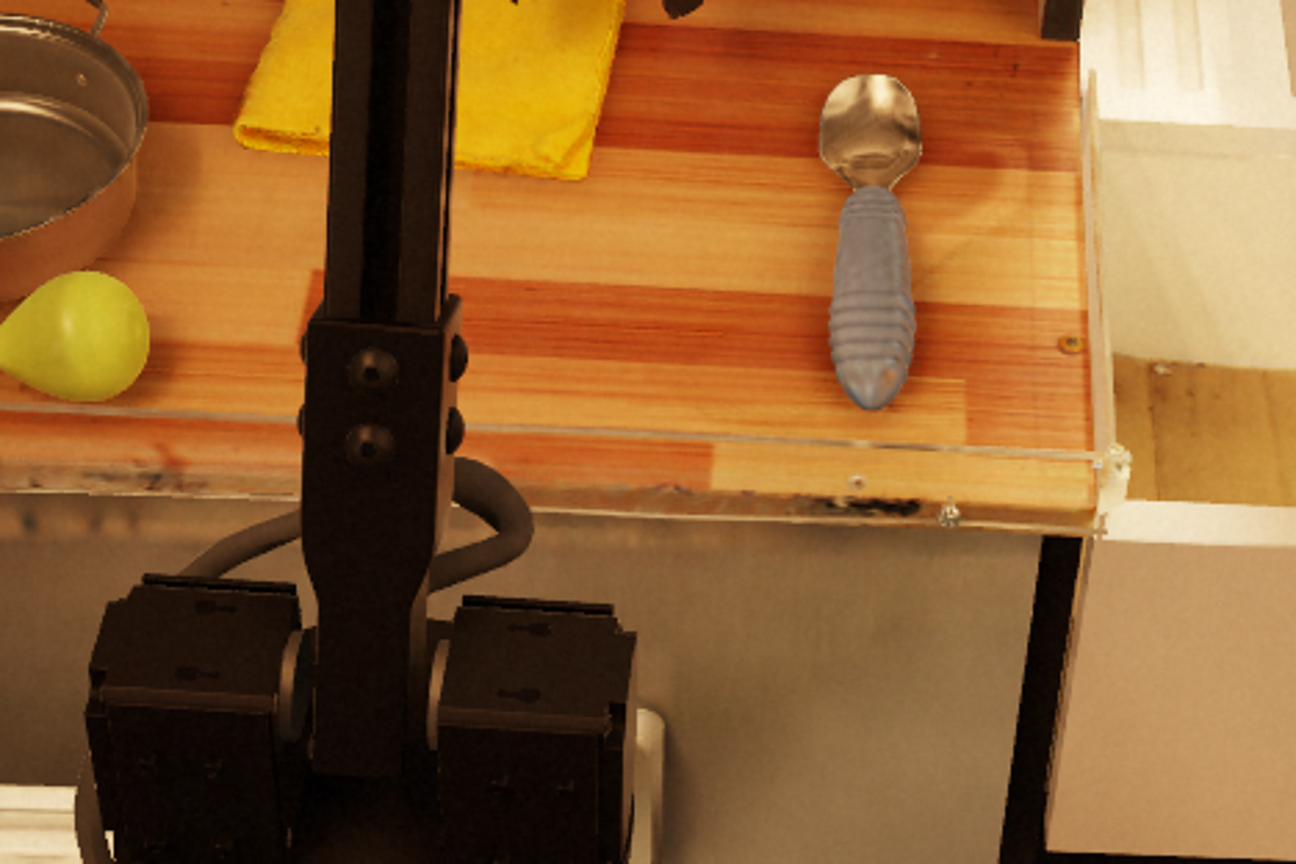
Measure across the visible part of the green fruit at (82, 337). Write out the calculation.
Physical size ≈ 3.5 cm
Edges: (19, 306), (143, 368)
Size in pixels = sqrt((143 - 19)^2 + (368 - 306)^2) = 139 px
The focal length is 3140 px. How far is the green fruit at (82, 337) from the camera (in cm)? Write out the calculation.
Depth = focal length * physical size / size in pixels = 3140 * 3.5 / 139 = 79.1 cm
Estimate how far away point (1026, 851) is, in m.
0.975
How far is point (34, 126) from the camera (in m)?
0.914
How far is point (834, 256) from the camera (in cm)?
90.7
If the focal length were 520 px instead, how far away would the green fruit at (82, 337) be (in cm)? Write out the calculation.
Depth = focal length * physical size / size in pixels = 520 * 3.5 / 139 = 13.1 cm
